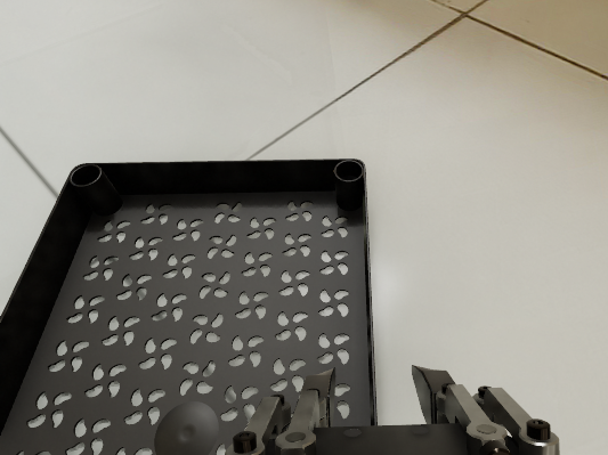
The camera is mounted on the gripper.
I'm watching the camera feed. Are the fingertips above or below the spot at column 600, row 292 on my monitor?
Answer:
In the photo, the fingertips are below the spot at column 600, row 292.
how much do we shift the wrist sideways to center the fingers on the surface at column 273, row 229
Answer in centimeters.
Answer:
About 7.2 cm to the left.
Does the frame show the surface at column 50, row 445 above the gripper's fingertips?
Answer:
No.
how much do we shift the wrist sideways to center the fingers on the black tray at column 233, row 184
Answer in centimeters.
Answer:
About 10.5 cm to the left.
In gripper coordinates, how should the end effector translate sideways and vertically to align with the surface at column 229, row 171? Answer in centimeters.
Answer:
Move the gripper 10.5 cm to the left and 12.0 cm up.
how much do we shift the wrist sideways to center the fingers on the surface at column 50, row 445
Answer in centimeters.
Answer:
About 18.1 cm to the left.
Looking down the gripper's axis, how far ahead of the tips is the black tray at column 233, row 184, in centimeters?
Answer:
Something like 11.6 cm.
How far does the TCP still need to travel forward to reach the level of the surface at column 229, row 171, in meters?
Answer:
Roughly 0.105 m.
